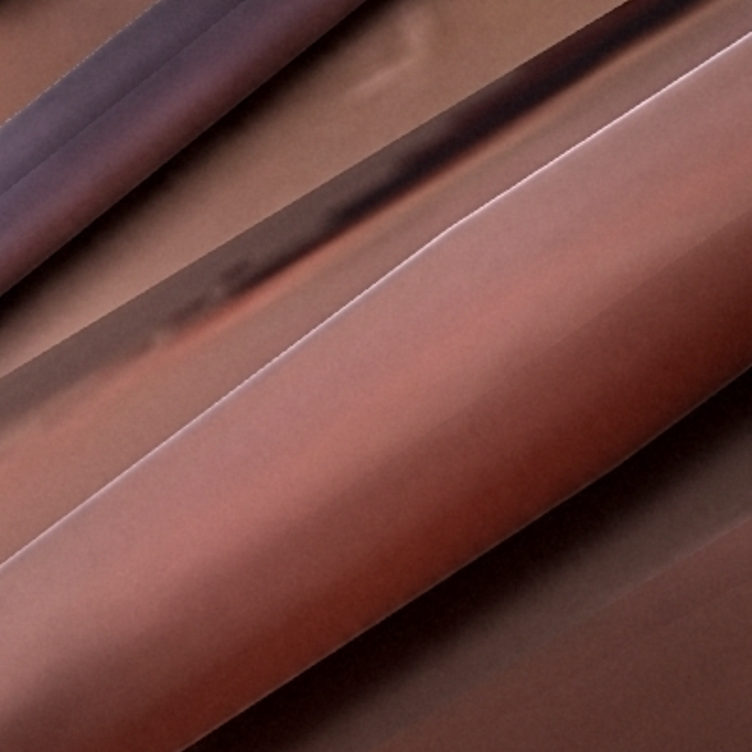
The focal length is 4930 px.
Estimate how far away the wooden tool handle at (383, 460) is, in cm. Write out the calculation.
Physical span ~ 2.9 cm
Endpoints: (303, 336), (456, 571)
Span in pixels = sqrt((456 - 303)**2 + (571 - 336)**2) = 280 px
Depth = focal length * physical span / span in pixels = 4930 * 2.9 / 280 = 51.1 cm
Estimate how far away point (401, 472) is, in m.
0.49
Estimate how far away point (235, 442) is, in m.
0.50
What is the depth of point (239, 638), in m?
0.50
